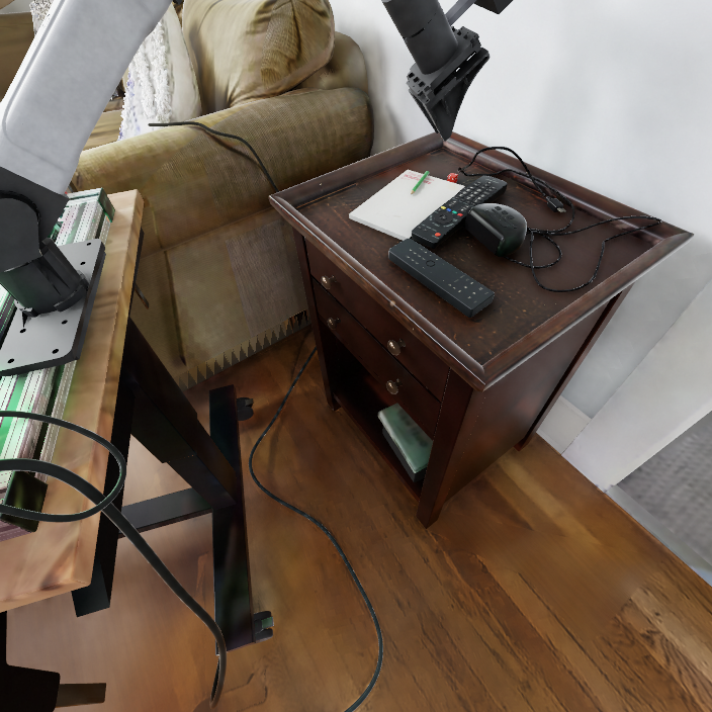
camera depth of the black remote seen at 484,191 (mm):
649
point 441,25 depth (from camera) (mm):
482
point 140,505 z distance from camera (mm):
930
point 480,258 → the black remote seen at 484,191 length (mm):
150
point 416,365 distance from point 529,599 (mm):
674
depth reading for point 416,365 (mm):
583
measured depth of point 691,117 (mm):
524
point 480,258 depth from viewpoint (mm):
583
